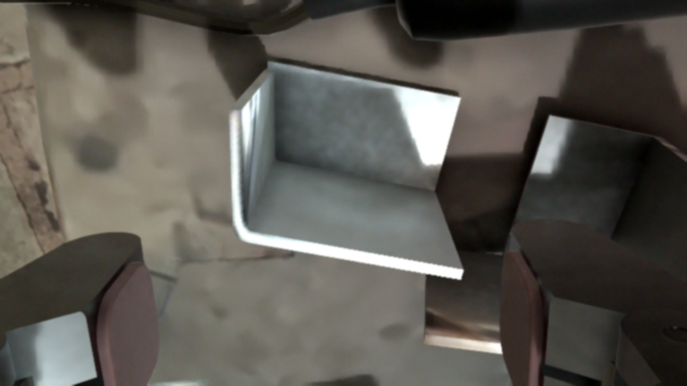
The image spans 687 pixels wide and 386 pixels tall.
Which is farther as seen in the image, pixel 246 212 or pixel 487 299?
pixel 487 299

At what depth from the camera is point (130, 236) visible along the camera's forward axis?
14.7 cm

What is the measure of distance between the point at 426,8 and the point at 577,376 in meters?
0.106

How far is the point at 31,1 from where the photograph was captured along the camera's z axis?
20.5 centimetres

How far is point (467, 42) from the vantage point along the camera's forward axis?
0.702 feet

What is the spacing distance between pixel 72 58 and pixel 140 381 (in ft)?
0.474

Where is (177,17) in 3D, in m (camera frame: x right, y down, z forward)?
(-0.062, -0.065, 0.206)

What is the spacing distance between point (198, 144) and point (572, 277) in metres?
0.164

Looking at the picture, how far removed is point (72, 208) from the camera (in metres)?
0.244

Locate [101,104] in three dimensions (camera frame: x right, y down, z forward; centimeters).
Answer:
(-9.9, -3.6, 22.6)

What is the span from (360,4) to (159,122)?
0.099 metres

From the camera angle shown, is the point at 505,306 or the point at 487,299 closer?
the point at 505,306

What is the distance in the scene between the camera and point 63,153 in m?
0.234

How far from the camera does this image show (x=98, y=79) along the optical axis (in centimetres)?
22.2

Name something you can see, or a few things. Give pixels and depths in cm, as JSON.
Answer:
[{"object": "steel angle bracket", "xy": [333, 128], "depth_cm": 22.5}]

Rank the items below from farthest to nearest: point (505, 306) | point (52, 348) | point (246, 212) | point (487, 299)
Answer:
1. point (487, 299)
2. point (246, 212)
3. point (505, 306)
4. point (52, 348)

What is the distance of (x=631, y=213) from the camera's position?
217mm

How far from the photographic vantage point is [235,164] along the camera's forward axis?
16.0cm
